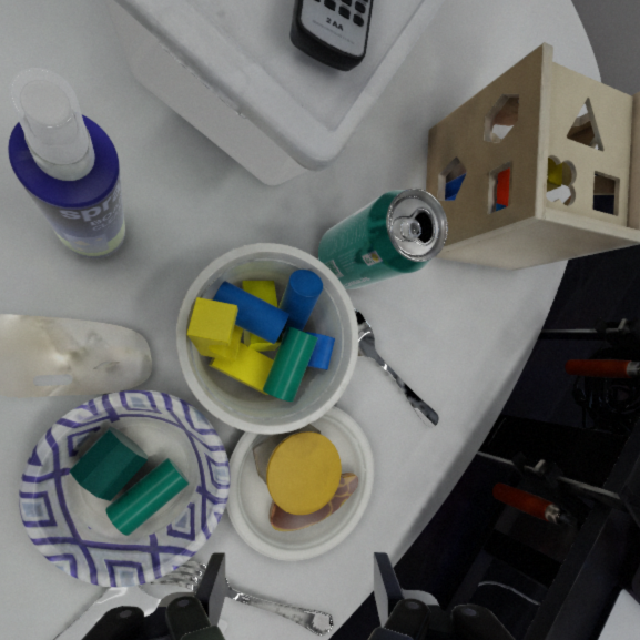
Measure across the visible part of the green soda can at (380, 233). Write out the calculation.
True size ≈ 6.3 cm
Edges: (363, 207), (406, 273)
Size in the image = sqrt((406 - 363)^2 + (273 - 207)^2) = 79 px
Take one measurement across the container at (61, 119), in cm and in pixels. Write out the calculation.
True size ≈ 2.6 cm
Edges: (22, 128), (78, 102)
Size in the image = sqrt((78 - 22)^2 + (128 - 102)^2) = 62 px
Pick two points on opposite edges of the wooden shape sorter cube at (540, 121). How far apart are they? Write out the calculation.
True size ≈ 20.7 cm
Edges: (533, 267), (544, 42)
Size in the image = sqrt((544 - 533)^2 + (267 - 42)^2) = 225 px
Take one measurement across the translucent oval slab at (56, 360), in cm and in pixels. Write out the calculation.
True size ≈ 6.2 cm
Edges: (54, 395), (59, 318)
Size in the image = sqrt((59 - 54)^2 + (395 - 318)^2) = 77 px
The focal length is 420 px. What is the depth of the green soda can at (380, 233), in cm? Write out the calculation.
Depth = focal length * true size / size in the image = 420 * 6.3 / 79 = 33.5 cm
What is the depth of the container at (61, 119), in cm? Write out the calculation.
Depth = focal length * true size / size in the image = 420 * 2.6 / 62 = 17.6 cm
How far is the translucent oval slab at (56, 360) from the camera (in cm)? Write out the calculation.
Depth = focal length * true size / size in the image = 420 * 6.2 / 77 = 33.8 cm
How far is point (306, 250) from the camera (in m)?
0.410
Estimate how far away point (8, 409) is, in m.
0.321
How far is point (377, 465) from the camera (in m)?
0.445
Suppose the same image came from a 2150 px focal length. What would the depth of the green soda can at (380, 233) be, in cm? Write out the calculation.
Depth = focal length * true size / size in the image = 2150 * 6.3 / 79 = 171.5 cm
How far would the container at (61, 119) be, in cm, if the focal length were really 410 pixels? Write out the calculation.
Depth = focal length * true size / size in the image = 410 * 2.6 / 62 = 17.2 cm
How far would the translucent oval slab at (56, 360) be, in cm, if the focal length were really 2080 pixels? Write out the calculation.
Depth = focal length * true size / size in the image = 2080 * 6.2 / 77 = 167.5 cm
